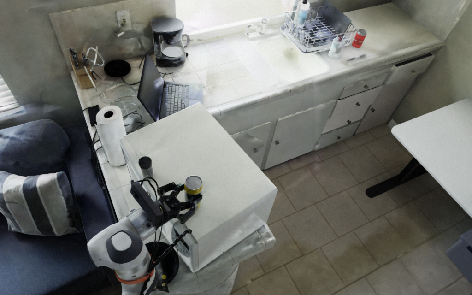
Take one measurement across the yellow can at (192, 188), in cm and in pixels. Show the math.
Physical size ~ 5.6 cm
Edges: (184, 188), (202, 188)
Apparent size = 202 - 184 = 18 px
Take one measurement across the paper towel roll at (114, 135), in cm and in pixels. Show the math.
Physical size ~ 11.4 cm
Edges: (100, 138), (126, 133)
Apparent size = sqrt((126 - 100)**2 + (138 - 133)**2) = 26 px
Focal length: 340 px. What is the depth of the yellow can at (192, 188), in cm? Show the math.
Distance from the camera = focal length * physical size / apparent size = 340 * 5.6 / 18 = 105.8 cm
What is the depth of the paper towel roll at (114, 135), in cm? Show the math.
Distance from the camera = focal length * physical size / apparent size = 340 * 11.4 / 26 = 149.1 cm
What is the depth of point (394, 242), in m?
2.510
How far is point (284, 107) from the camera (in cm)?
217.0
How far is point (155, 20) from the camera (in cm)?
191.6
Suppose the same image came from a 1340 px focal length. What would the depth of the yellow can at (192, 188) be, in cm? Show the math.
Distance from the camera = focal length * physical size / apparent size = 1340 * 5.6 / 18 = 416.9 cm
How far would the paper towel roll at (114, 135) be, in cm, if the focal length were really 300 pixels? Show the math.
Distance from the camera = focal length * physical size / apparent size = 300 * 11.4 / 26 = 131.5 cm
